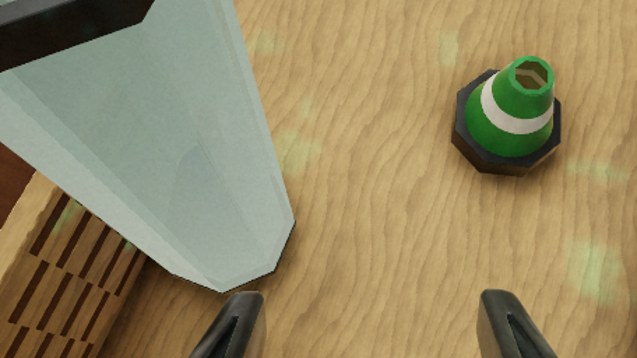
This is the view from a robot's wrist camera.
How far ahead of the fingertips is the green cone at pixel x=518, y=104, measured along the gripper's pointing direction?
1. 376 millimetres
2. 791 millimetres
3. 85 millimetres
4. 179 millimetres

3.

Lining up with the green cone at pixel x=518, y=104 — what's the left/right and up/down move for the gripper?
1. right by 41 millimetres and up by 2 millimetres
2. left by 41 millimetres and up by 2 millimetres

1.

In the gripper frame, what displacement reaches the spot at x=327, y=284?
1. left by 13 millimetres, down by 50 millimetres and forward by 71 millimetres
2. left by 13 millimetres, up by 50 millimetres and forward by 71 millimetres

1.

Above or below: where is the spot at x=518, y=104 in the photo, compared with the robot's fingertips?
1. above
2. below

1.

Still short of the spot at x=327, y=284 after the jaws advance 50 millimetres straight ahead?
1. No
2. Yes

2.

